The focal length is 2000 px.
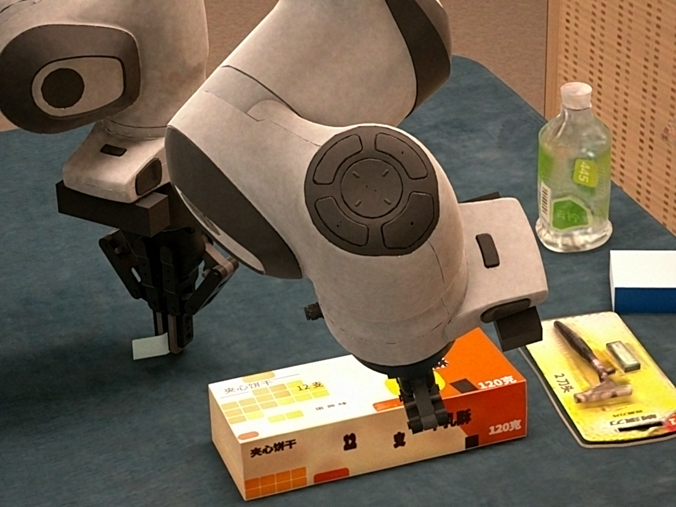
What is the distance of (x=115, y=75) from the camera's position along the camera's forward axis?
1487 millimetres

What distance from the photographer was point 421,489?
1489mm

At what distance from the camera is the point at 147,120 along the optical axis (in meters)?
1.53

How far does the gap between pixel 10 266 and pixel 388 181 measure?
86.9cm

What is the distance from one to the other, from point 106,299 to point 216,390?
0.884 feet

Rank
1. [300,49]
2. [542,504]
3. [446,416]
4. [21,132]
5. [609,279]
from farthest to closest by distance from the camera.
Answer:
[21,132]
[609,279]
[542,504]
[446,416]
[300,49]

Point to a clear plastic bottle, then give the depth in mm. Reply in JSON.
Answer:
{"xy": [588, 157], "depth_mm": 1754}

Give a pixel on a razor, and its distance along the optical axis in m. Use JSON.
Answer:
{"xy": [591, 363], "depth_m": 1.600}

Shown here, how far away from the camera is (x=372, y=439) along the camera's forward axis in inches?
59.02

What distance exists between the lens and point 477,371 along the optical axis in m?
1.53

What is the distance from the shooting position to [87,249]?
1847mm

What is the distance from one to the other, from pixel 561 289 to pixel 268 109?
0.73 metres

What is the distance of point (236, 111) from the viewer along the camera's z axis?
3.513ft

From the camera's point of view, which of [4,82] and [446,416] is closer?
[446,416]

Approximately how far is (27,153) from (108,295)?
32.1 centimetres

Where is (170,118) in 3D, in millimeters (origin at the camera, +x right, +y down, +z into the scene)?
(-129, -104, 1533)

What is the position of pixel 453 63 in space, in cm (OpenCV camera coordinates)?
(12.8, -21.0, 219.8)

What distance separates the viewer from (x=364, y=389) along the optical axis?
1519 mm

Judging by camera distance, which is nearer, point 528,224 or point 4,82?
point 528,224

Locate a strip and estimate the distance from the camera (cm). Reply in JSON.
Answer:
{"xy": [154, 349], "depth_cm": 166.1}
